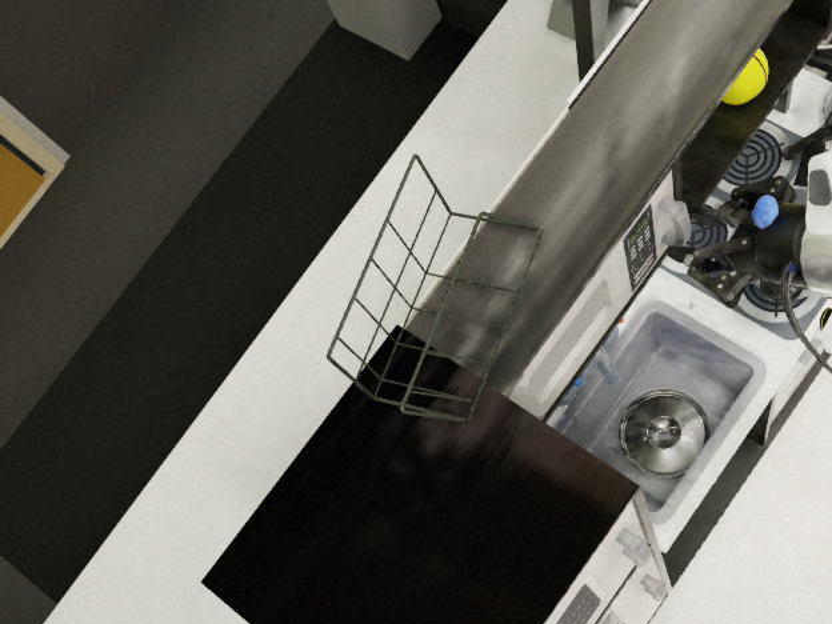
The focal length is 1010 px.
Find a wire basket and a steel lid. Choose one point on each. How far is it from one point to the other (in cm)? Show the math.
Wire basket: at (510, 220), depth: about 94.6 cm
Steel lid: at (636, 423), depth: about 134.2 cm
Offset in the image plane: about 26.6 cm
Depth offset = 134.2 - 94.6 = 39.6 cm
Straight-line distance = sqrt(offset in the image plane^2 + depth offset^2) = sqrt(26.6^2 + 39.6^2) = 47.7 cm
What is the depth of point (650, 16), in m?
1.025
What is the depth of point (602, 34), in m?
1.360
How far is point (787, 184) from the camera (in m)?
0.975
